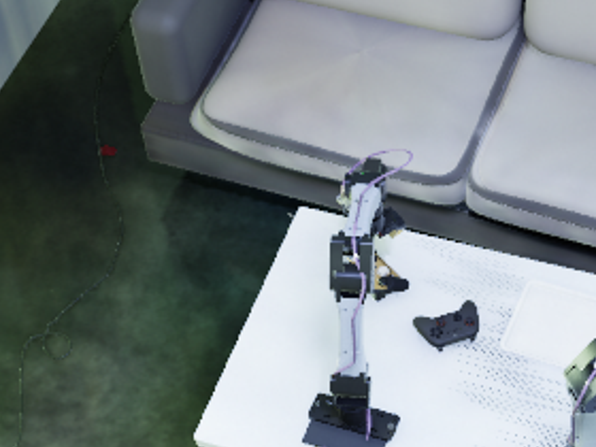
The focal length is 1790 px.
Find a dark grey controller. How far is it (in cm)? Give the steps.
Pixel: (448, 328)
Opposite edges: (422, 336), (478, 318)
Span in the image = sqrt((478 - 422)**2 + (336 - 318)**2) = 59 px
Physical span ~ 13.6 cm
Distance from the camera = focal length * physical span / span in the image = 1790 * 13.6 / 59 = 412.6 cm
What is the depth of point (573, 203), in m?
4.424
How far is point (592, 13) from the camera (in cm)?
450.6
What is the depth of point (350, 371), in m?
3.890
